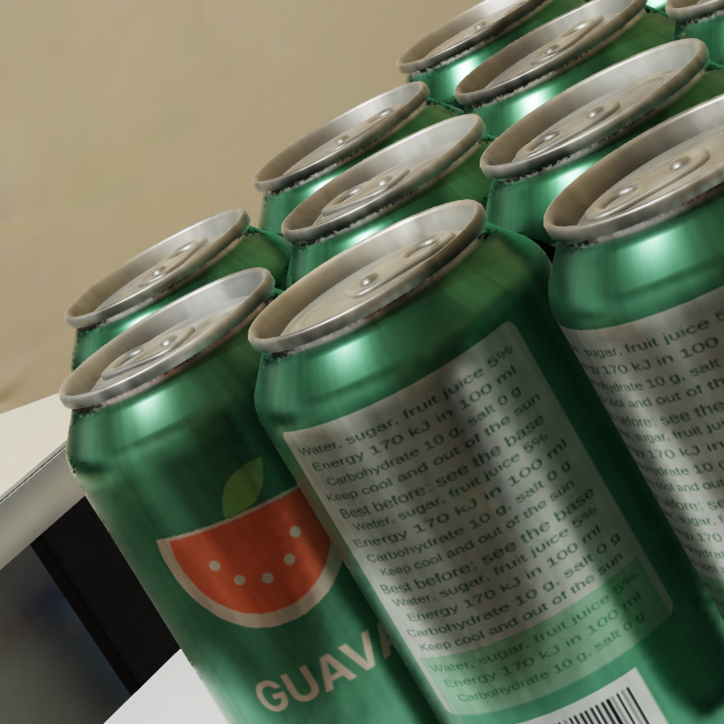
Tell me the distance between the camera and pixel (201, 659). (Unit: centimetres) Round it. Number only. 54
Distance of pixel (603, 582) from the lens? (Unit: centimetres) Round it. Number only. 47
is pixel (630, 37) behind pixel (332, 355) depth-wise yes
What's the range from the camera to pixel (555, 496)? (Unit: centimetres) Round it. Number only. 47
So how far away from us is pixel (0, 519) in this picture? (Unit: centimetres) Round it. Number only. 77
Can you measure pixel (555, 496) to pixel (603, 582)? (Unit: centimetres) Round it. Number only. 2
